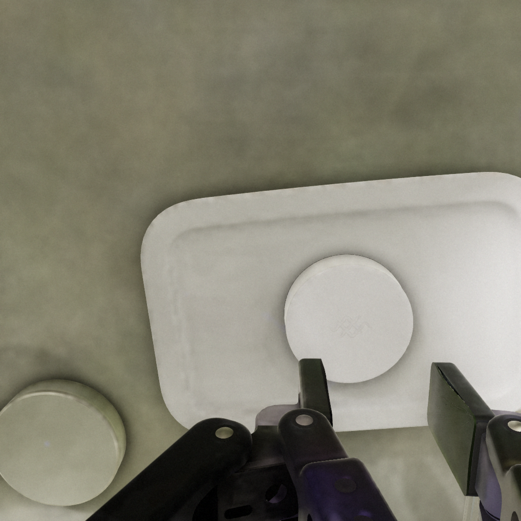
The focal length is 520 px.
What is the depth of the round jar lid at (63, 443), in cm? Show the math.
True size ≈ 6.5 cm
Edges: (63, 379), (63, 506)
Size in the image = 506 − 379 = 127 px
Depth = focal length × true size / size in the image = 520 × 6.5 / 127 = 26.6 cm
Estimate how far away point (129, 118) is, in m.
0.225
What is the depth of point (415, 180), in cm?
19.6
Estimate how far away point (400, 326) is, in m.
0.199
